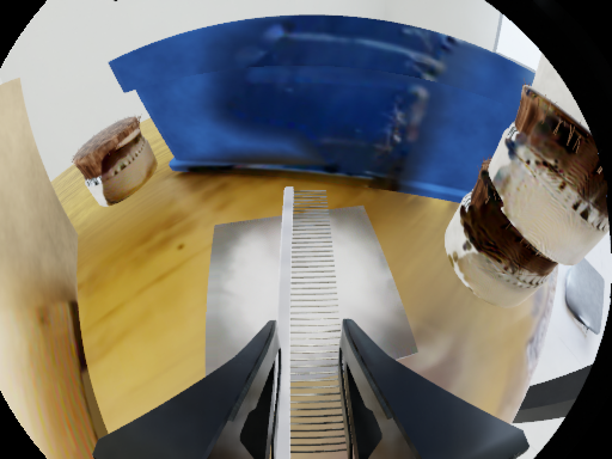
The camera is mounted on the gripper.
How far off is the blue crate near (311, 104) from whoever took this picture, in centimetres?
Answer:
15.0cm
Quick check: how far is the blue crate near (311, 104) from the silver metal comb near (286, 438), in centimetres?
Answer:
18.5cm
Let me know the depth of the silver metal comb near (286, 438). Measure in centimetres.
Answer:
6.4cm
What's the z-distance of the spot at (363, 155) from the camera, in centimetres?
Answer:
17.7cm
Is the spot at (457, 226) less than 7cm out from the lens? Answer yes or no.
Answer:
no
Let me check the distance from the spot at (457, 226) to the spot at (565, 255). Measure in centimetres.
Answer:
7.7cm
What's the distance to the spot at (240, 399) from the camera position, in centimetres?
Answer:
4.0cm
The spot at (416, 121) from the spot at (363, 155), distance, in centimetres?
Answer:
5.0cm
